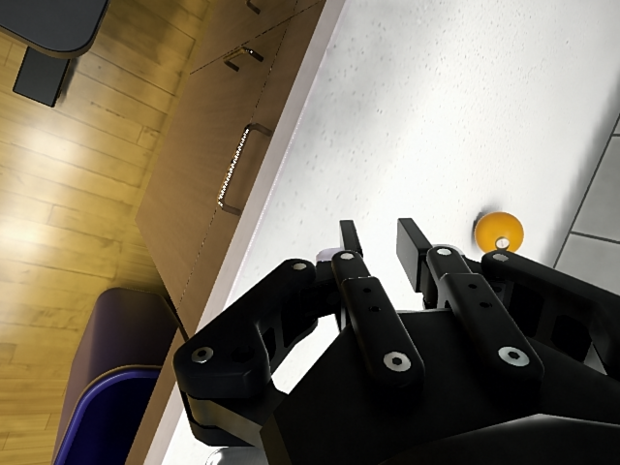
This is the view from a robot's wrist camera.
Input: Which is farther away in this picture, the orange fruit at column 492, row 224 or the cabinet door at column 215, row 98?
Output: The cabinet door
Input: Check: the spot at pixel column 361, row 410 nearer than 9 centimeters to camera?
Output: Yes
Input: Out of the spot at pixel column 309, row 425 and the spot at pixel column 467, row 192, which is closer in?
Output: The spot at pixel column 309, row 425
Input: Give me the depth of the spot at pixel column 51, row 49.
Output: 20.6 centimeters
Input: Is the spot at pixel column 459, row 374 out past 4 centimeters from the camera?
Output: Yes
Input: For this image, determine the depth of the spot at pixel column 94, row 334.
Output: 80.7 centimeters
